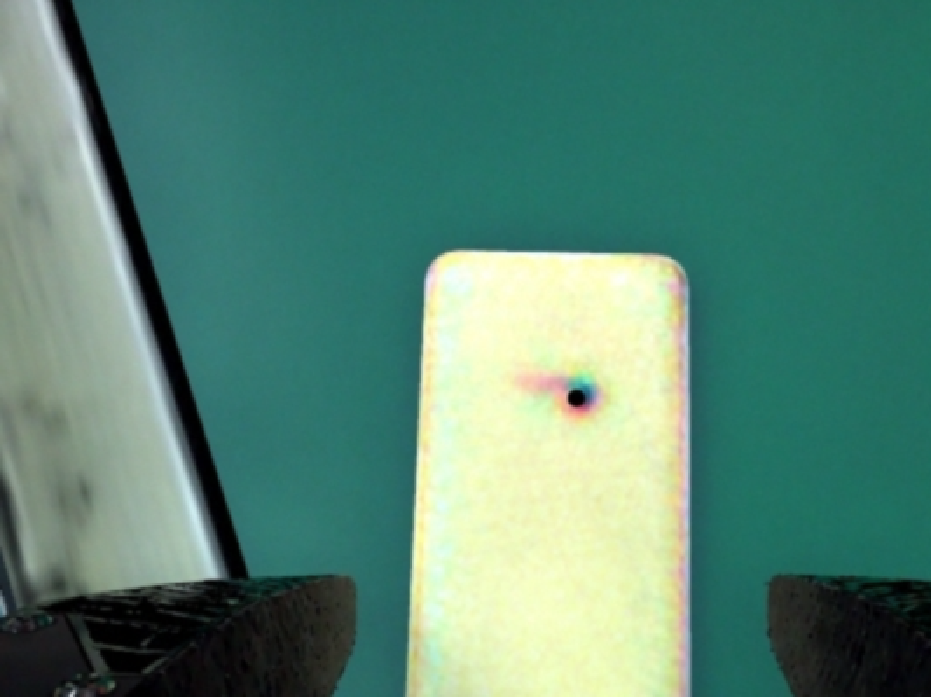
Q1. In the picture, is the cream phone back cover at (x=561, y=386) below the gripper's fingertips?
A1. No.

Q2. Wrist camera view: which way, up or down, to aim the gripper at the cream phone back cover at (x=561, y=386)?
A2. Up.

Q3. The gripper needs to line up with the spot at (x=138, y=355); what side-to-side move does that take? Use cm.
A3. Left by 8.0 cm.

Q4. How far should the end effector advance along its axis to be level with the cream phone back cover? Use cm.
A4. Roughly 0.8 cm.

